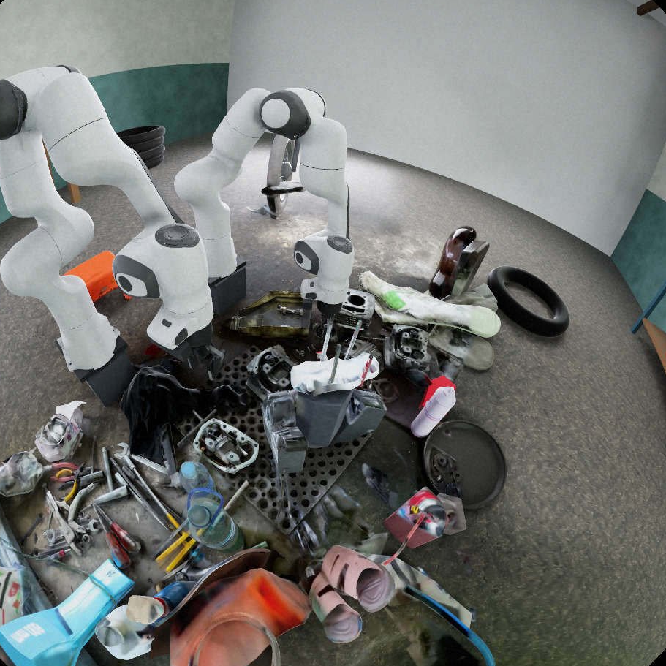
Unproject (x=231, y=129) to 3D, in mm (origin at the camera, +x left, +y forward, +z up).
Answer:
(244, 636, 493)

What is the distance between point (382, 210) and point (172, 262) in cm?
171.7

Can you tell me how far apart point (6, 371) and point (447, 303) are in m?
1.680

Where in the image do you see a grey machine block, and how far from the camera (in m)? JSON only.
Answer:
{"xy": [289, 422], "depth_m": 0.612}

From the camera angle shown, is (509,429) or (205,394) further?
(509,429)

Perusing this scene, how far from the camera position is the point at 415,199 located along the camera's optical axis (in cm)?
218.1

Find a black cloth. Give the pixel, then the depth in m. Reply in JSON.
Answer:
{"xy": [150, 411], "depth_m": 0.708}

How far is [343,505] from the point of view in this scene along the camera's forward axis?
69.4cm

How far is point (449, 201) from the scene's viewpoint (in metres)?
2.311

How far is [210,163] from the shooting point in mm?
735

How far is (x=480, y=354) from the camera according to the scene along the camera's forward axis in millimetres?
1079

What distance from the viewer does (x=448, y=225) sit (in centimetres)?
193.2

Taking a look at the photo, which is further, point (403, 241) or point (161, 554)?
point (403, 241)

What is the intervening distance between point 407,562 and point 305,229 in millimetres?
1478

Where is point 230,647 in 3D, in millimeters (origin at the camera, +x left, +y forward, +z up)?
(157, 308, -493)

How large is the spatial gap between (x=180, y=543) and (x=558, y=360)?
152.3cm

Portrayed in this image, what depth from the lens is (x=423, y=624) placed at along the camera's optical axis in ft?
1.614

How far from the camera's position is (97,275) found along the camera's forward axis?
0.924 meters

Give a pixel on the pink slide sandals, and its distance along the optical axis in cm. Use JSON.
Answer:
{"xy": [350, 573], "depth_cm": 46.0}

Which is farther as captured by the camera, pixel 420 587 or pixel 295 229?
pixel 295 229
